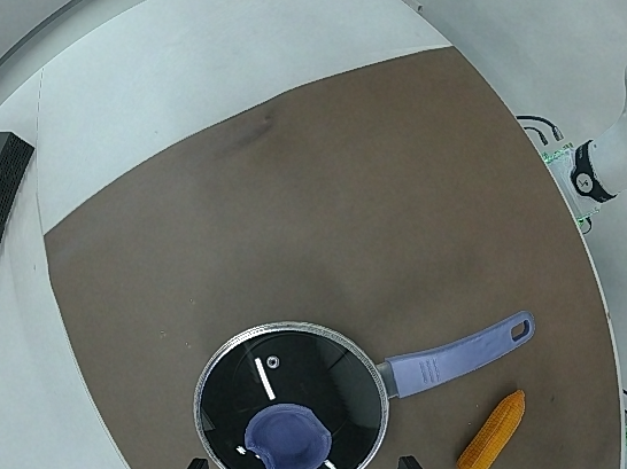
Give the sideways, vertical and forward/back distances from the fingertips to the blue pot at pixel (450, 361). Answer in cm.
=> right by 13.4; up by 2.0; forward by 11.2
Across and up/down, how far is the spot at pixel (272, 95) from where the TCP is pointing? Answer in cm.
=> left by 4.1; up by 36.2
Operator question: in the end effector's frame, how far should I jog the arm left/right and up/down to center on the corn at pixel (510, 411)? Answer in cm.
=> right by 26.6; down by 7.5
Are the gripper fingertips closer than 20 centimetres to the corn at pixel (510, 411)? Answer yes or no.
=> no
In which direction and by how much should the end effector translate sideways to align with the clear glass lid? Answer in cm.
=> left by 1.0
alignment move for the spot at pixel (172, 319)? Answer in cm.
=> left by 15.3; up by 5.2
